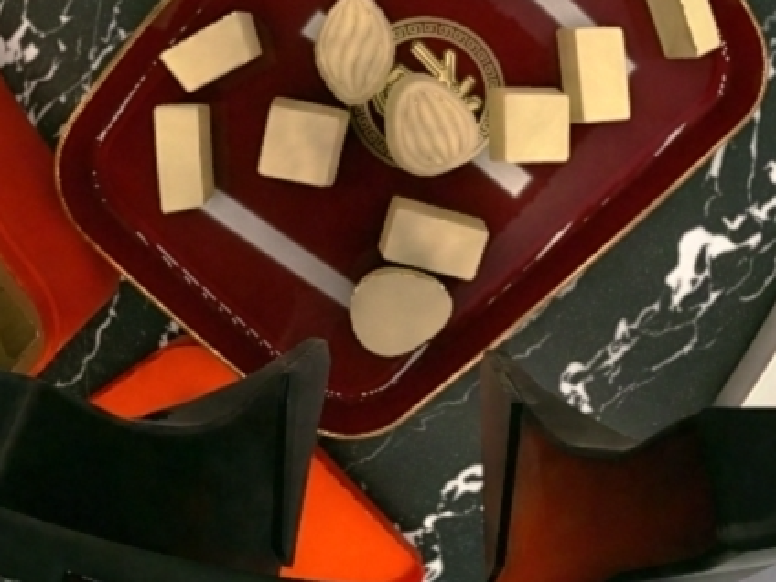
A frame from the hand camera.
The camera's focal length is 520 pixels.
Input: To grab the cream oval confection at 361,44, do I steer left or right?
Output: Left.
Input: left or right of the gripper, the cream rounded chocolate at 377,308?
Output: Left.
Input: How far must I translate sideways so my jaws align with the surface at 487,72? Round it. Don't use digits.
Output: Right: one inch.
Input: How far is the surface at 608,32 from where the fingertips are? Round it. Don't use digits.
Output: Five inches.
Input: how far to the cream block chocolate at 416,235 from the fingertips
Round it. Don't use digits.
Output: Two inches.
